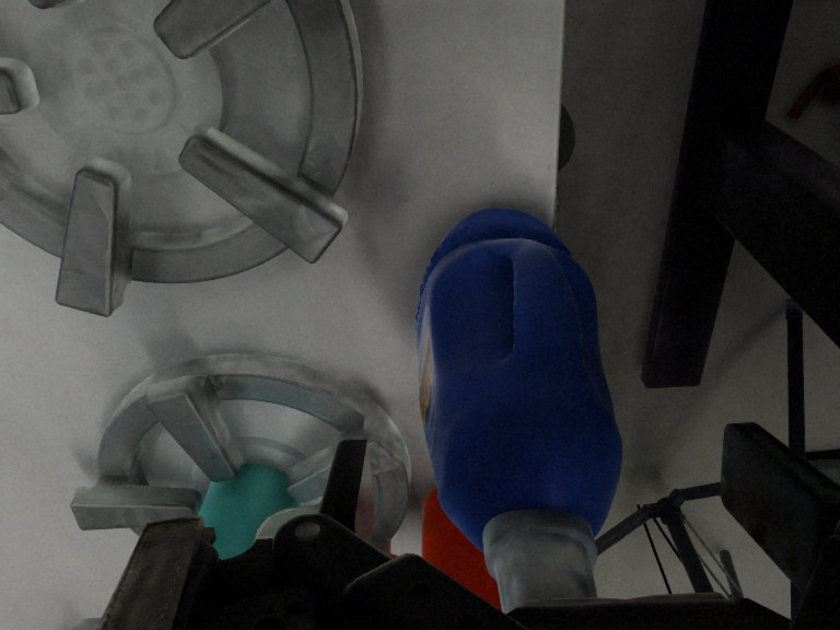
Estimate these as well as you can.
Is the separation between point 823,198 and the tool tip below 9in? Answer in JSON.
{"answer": false}
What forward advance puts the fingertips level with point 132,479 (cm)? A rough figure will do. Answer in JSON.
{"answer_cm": 9}
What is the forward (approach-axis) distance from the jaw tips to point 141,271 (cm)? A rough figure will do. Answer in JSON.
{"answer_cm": 5}
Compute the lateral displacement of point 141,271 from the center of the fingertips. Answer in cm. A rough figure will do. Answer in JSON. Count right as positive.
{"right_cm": -12}
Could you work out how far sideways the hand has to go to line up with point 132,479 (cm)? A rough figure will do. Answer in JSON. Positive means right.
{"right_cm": -15}
